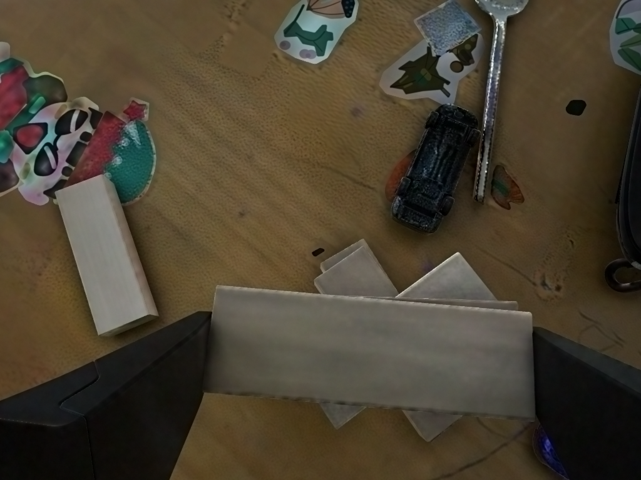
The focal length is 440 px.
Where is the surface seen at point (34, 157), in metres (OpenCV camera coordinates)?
(-0.153, -0.044, 0.238)

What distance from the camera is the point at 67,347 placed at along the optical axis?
0.215 meters

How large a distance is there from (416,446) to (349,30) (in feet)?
0.744

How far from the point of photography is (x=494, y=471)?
0.670 feet

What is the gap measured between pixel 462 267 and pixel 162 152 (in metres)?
0.167

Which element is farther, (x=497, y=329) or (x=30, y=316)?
(x=30, y=316)

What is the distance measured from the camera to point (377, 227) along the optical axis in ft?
0.758

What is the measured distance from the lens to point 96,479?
2.45 inches

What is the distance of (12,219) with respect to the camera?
229 millimetres

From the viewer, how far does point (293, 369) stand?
101mm

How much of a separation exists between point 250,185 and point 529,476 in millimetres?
194

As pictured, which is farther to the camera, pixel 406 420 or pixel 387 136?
pixel 387 136

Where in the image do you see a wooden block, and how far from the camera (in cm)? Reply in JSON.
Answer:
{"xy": [476, 355], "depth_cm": 10.2}

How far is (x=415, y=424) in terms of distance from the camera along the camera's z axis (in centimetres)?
16.8

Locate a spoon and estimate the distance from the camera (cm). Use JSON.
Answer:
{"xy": [499, 15], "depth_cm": 25.5}

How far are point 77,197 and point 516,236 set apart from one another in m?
0.222

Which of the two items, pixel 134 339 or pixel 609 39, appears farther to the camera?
pixel 609 39

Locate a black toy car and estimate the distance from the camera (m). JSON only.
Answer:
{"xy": [429, 171], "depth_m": 0.218}

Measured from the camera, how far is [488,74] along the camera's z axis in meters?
0.245

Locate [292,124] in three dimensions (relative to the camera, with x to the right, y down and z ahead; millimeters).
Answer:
(-15, -64, 245)
